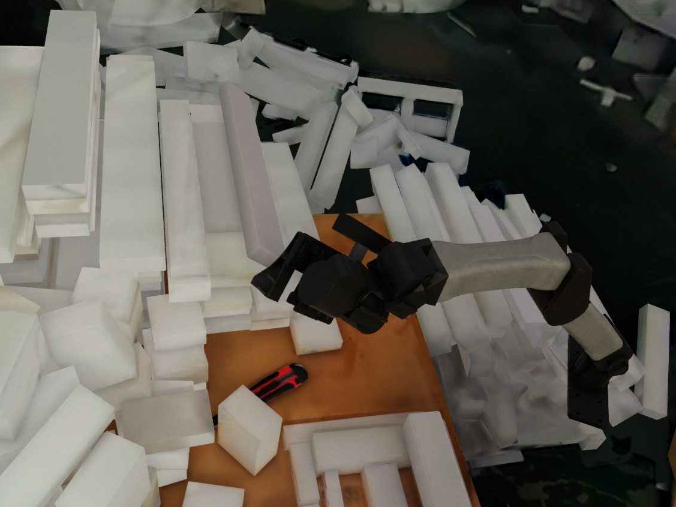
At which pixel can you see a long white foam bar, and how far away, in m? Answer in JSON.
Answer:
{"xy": [243, 149], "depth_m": 1.126}

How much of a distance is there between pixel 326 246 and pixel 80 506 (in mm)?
433

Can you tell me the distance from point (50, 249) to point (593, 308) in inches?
34.84

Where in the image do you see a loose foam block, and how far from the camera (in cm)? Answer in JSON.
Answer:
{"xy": [4, 371], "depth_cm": 65.0}

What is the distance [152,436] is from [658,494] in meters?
1.529

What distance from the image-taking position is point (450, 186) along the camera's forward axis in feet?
5.084

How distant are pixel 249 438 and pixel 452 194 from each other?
873 mm

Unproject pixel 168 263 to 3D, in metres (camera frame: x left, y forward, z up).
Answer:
(0.256, 0.935, -0.015)

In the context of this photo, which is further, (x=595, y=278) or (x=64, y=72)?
(x=595, y=278)

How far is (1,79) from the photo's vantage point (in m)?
0.984

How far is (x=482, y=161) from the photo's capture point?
2.745m

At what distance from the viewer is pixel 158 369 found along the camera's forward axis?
92.9 centimetres

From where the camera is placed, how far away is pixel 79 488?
0.659m

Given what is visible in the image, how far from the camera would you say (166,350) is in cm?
95.5

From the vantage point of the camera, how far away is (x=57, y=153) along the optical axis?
86.2 centimetres

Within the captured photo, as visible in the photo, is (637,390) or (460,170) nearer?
(637,390)

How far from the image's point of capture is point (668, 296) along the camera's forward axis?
2318mm

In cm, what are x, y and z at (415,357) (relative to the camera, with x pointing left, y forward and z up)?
(-14.1, 113.9, -19.0)

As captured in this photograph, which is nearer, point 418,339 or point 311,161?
point 418,339
